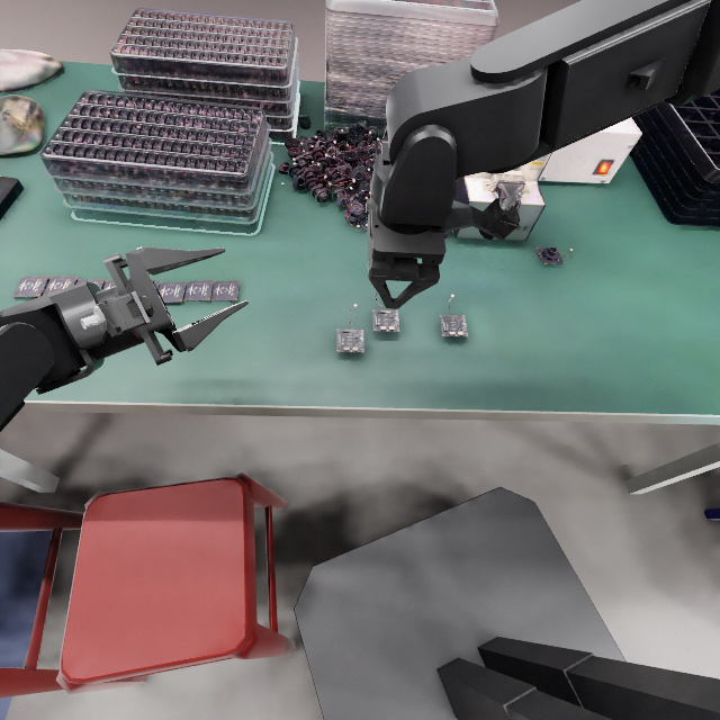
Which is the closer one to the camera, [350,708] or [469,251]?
[469,251]

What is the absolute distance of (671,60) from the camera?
290 mm

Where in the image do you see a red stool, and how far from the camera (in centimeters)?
(155, 566), 69.7 centimeters

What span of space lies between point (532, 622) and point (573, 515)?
463mm

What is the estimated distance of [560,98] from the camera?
28.7cm

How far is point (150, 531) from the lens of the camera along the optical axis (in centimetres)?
72.3

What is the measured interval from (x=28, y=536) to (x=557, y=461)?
1.52m

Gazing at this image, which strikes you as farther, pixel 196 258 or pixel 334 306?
pixel 334 306

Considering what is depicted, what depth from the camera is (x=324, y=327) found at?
606 mm

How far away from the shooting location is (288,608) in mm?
1066

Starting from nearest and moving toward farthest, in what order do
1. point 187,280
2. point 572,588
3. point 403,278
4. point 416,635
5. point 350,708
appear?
point 403,278
point 187,280
point 350,708
point 416,635
point 572,588

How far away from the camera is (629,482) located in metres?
1.29

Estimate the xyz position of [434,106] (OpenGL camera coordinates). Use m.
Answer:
(0.051, 0.172, -0.283)

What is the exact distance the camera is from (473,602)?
89.0 centimetres

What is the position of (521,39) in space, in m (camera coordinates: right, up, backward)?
(0.109, 0.216, -0.282)

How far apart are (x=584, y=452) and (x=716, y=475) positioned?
1.411 ft

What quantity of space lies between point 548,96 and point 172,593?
0.81m

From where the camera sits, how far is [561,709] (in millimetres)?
455
